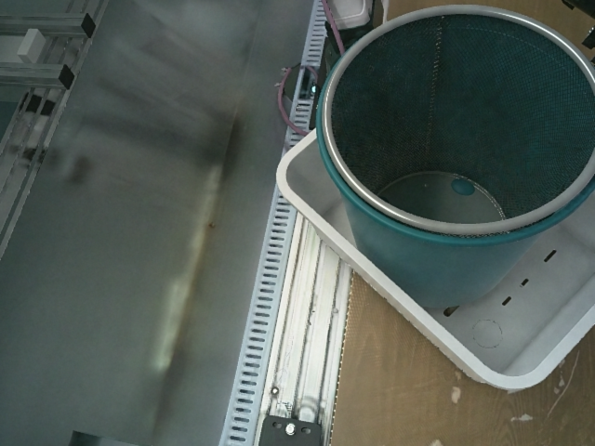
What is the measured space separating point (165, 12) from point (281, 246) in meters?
0.51

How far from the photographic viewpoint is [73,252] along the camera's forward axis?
0.80 m

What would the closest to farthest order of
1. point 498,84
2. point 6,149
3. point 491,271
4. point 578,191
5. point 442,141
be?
point 578,191 → point 491,271 → point 498,84 → point 442,141 → point 6,149

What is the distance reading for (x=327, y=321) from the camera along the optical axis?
2.315ft

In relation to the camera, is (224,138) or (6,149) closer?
(224,138)

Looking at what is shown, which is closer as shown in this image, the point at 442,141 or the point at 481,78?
the point at 481,78

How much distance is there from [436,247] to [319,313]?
0.955 feet

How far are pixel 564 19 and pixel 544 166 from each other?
42.6 cm

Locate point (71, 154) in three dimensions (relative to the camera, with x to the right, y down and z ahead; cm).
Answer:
(-36.5, -11.0, 88.2)

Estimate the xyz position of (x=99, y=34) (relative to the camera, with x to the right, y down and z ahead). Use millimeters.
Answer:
(-358, -341, 991)

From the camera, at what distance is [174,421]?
680mm

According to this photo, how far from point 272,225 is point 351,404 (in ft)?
0.87

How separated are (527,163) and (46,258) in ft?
2.18

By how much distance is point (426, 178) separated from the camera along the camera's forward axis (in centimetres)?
73.6

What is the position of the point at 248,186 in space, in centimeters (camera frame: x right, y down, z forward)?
(-7.2, -5.4, 81.2)

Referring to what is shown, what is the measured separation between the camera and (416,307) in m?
0.53

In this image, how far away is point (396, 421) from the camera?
0.64 m

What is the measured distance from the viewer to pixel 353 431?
25.36 inches

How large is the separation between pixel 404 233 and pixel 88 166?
61.1cm

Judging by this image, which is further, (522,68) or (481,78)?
(481,78)

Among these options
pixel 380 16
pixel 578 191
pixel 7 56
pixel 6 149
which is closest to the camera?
pixel 578 191

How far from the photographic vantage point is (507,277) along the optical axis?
2.221ft

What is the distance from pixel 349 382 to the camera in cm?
66.9
